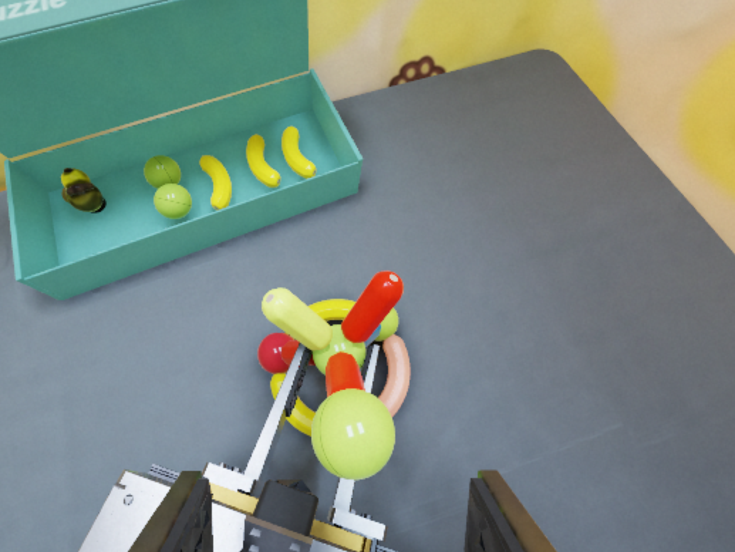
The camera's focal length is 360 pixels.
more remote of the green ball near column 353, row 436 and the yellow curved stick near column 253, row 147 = the yellow curved stick
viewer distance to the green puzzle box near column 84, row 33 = 24.3 cm
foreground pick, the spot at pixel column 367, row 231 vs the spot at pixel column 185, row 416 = the spot at pixel column 185, row 416
